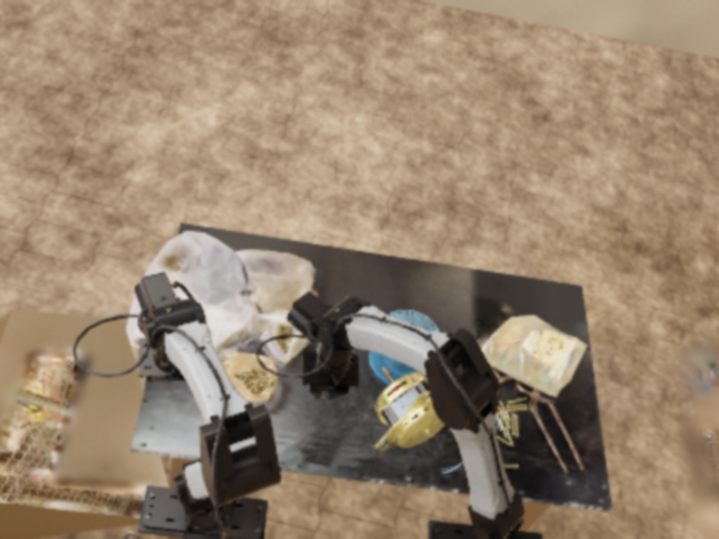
Is it more than 3.3 ft from the camera to the cream container near column 546, row 349? Answer yes or no.
Answer:
yes
Depth order question: does the surface at column 505, row 524 come after the surface at column 201, row 255 going away from the camera? Answer yes or no.
Answer:
no
What's the range from the camera to the surface at column 211, row 302, in feet? Use a full sentence.
Answer:
The z-distance from the camera to the surface at column 211, row 302 is 5.7 ft.
Depth reading at the surface at column 206, row 354, in feet? Use a full sentence.
Answer:
Looking through the camera, the surface at column 206, row 354 is about 4.1 ft away.
